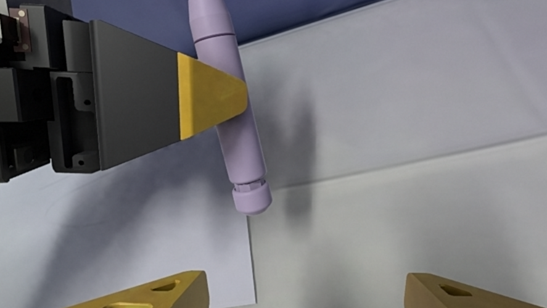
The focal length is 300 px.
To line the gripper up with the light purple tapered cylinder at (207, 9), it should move 5 centimetres left and 8 centimetres up.
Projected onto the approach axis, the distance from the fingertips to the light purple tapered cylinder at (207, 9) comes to 9 centimetres.
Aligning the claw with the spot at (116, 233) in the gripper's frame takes 16 centimetres left and 10 centimetres down.
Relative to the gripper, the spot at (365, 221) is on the right.
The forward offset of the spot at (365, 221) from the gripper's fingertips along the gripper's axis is 12 centimetres.
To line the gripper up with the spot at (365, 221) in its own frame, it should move 5 centimetres right and 6 centimetres down.
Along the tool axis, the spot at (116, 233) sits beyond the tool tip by 15 centimetres.
